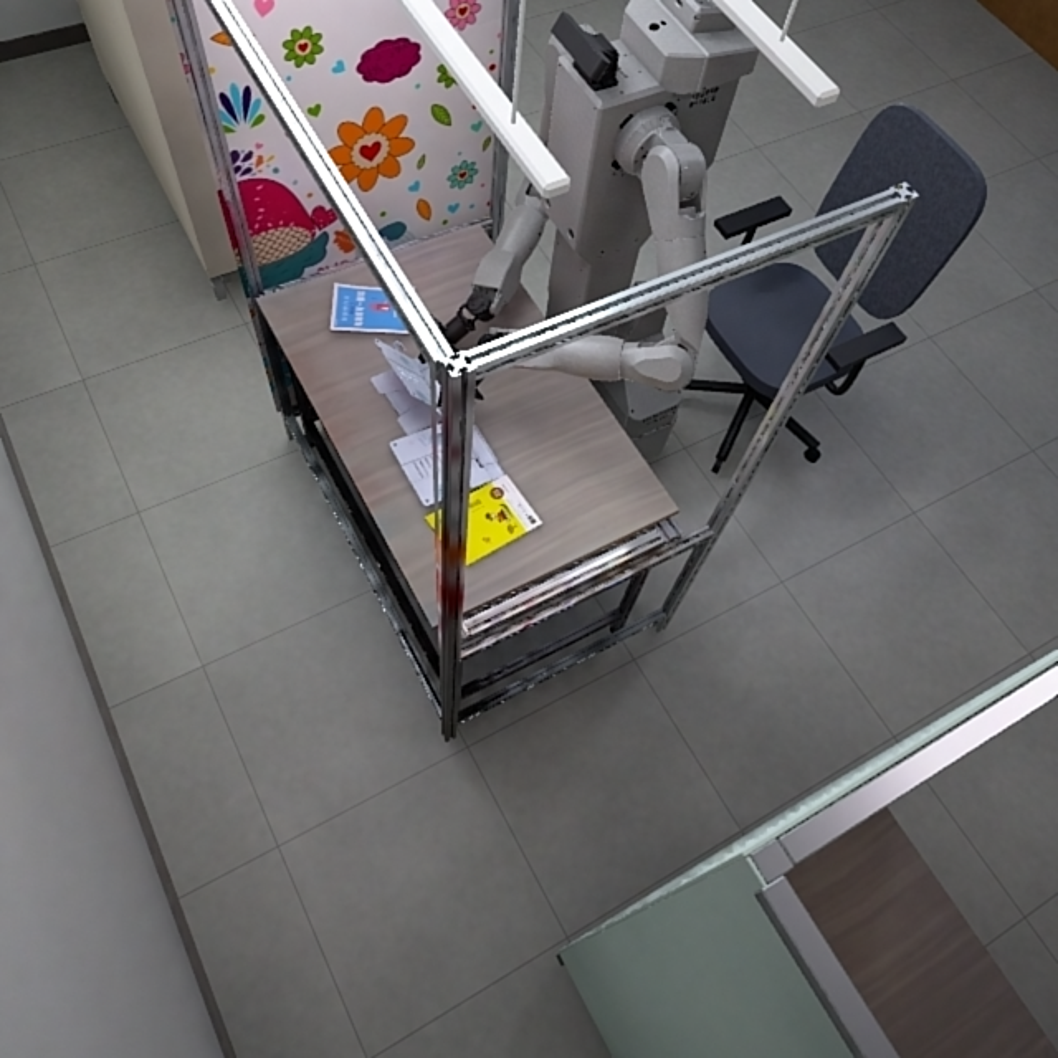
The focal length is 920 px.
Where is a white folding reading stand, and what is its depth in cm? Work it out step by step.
Location: (414, 376)
Edge pixels: (400, 342), (400, 424)
Apparent size = 424 - 342 = 82 px
Actual size: about 22.3 cm
Depth = focal length * actual size / apparent size = 920 * 22.3 / 82 = 250.2 cm
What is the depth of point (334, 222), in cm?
254.1
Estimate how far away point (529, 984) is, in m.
2.478
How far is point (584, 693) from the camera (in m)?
2.873
